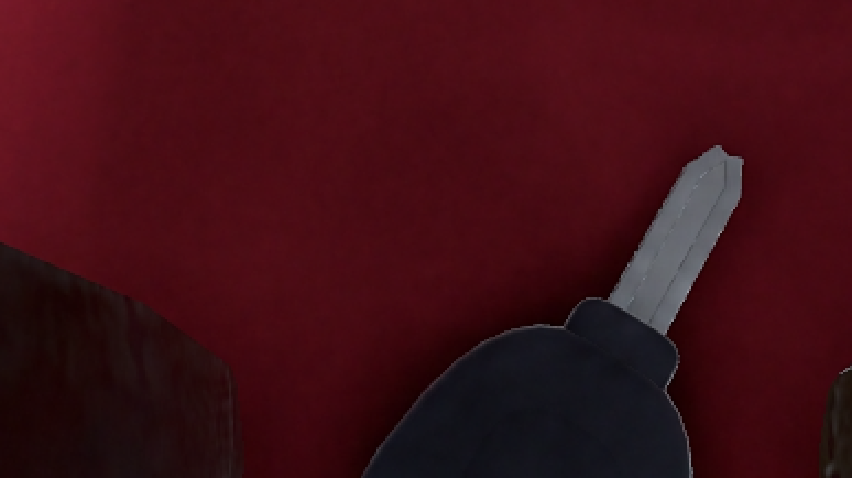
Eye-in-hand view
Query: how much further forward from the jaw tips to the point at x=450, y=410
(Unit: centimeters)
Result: The point at x=450, y=410: 1.3 cm.
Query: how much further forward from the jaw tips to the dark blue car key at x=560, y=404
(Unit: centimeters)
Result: The dark blue car key at x=560, y=404: 1.4 cm.
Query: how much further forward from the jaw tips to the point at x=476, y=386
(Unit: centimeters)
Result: The point at x=476, y=386: 1.5 cm.
